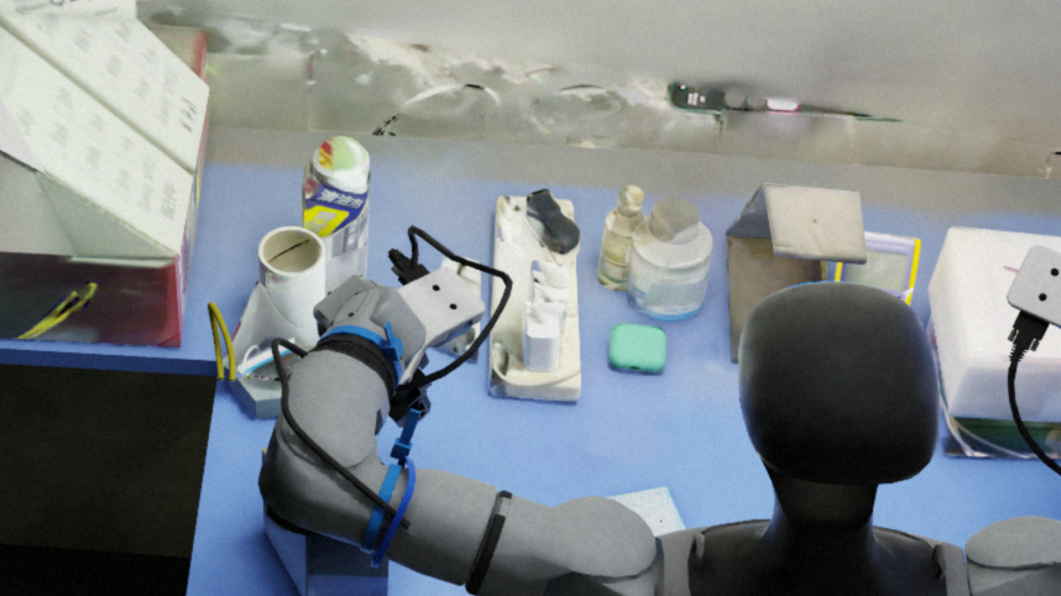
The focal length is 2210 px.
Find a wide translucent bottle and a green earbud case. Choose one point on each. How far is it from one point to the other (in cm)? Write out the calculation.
Wide translucent bottle: pixel (657, 270), depth ≈ 191.9 cm
Green earbud case: pixel (627, 344), depth ≈ 192.2 cm
Offset across the image ≈ 6.9 cm
Depth offset = 192.2 - 191.9 = 0.3 cm
Total distance = √(offset across the image² + depth offset²) = √(6.9² + 0.3²) = 6.9 cm
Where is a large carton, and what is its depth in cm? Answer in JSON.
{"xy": [119, 132], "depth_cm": 193.7}
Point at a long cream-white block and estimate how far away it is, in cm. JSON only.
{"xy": [526, 228], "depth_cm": 200.1}
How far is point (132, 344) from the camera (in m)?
1.92
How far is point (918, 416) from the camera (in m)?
1.21
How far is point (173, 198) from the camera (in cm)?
188.4
